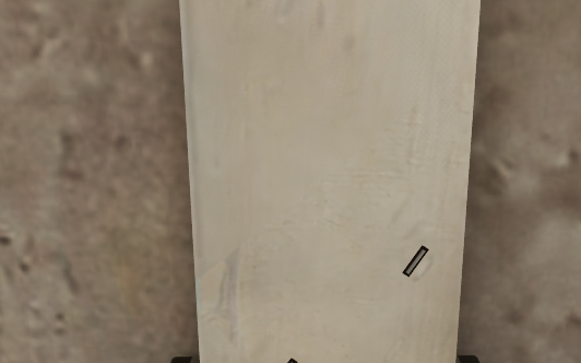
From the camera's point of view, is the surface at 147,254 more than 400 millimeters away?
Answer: no
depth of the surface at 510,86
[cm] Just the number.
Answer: 19.0
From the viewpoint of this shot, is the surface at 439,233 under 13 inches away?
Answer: yes
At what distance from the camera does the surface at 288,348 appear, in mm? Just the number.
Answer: 176
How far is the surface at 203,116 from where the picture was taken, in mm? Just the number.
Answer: 161
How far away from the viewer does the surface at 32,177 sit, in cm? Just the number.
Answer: 20.5
